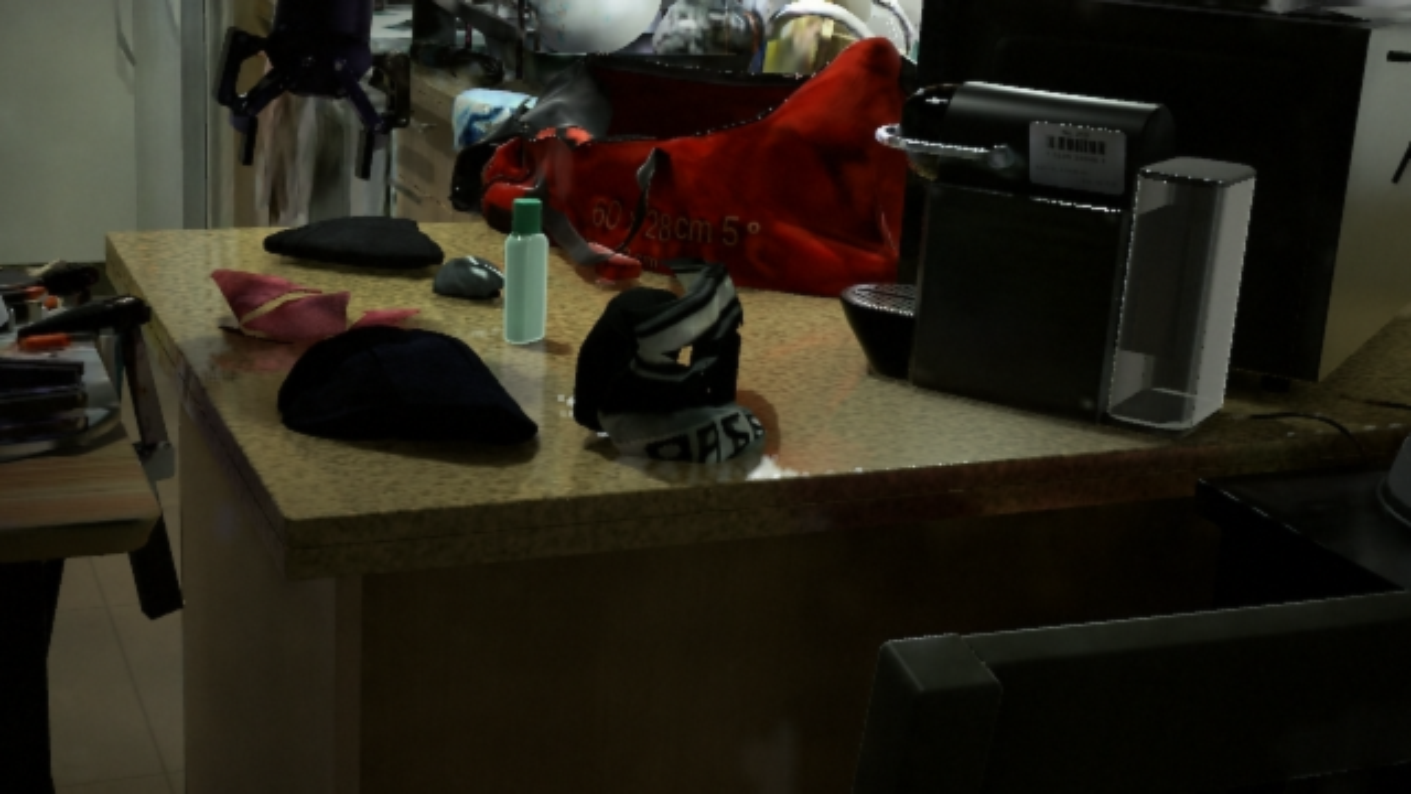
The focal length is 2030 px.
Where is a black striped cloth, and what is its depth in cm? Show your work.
Pixel: (644, 391)
Edges: (643, 287), (677, 460)
Apparent size = √((677 − 643)² + (460 − 287)²) = 176 px
True size ≈ 12.8 cm
Distance = focal length × true size / apparent size = 2030 × 12.8 / 176 = 147.6 cm
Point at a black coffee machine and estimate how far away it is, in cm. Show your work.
Pixel: (1059, 316)
Edges: (922, 226), (1238, 286)
Apparent size = √((1238 − 922)² + (286 − 226)²) = 322 px
True size ≈ 23.7 cm
Distance = focal length × true size / apparent size = 2030 × 23.7 / 322 = 149.4 cm
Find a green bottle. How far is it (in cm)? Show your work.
Pixel: (532, 287)
Edges: (523, 343), (527, 234)
Apparent size = √((527 − 523)² + (343 − 234)²) = 109 px
True size ≈ 8.9 cm
Distance = focal length × true size / apparent size = 2030 × 8.9 / 109 = 165.8 cm
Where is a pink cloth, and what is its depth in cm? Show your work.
Pixel: (307, 320)
Edges: (223, 295), (345, 320)
Apparent size = √((345 − 223)² + (320 − 295)²) = 125 px
True size ≈ 10.0 cm
Distance = focal length × true size / apparent size = 2030 × 10.0 / 125 = 162.4 cm
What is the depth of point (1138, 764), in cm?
66.8
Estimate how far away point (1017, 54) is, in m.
1.616
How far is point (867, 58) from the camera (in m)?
1.881
